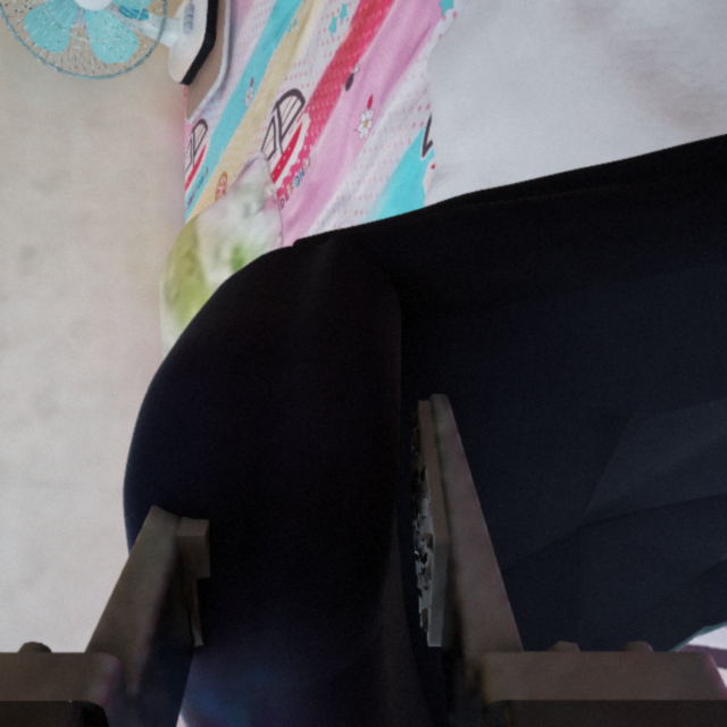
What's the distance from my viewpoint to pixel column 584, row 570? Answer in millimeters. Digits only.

254

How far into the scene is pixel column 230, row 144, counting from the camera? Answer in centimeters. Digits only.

143

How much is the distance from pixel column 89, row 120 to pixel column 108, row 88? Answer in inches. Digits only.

5

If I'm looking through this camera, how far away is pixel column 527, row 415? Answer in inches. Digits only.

7

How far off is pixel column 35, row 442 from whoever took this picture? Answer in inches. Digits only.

52

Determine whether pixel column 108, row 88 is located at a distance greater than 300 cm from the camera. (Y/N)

N

